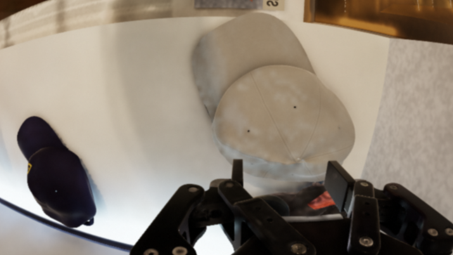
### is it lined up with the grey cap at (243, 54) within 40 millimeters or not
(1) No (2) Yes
(1)

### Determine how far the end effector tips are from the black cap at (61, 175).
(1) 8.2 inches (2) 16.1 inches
(2)

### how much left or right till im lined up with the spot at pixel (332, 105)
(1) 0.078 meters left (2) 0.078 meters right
(2)

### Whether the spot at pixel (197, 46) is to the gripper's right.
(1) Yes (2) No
(2)

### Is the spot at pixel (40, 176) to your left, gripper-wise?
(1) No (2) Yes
(2)

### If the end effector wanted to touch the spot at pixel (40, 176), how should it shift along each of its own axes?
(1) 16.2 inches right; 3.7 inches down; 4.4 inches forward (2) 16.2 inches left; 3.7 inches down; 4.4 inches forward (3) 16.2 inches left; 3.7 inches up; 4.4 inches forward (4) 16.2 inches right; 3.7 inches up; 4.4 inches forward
(2)

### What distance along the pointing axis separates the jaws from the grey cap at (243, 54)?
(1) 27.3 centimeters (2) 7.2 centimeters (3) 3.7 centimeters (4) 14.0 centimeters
(4)

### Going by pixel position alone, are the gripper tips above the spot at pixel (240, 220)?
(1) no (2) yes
(2)

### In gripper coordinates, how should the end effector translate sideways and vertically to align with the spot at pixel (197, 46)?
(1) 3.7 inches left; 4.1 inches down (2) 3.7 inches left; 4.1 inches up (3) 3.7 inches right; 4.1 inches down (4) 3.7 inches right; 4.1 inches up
(2)

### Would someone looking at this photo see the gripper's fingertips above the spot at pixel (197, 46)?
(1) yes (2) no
(2)

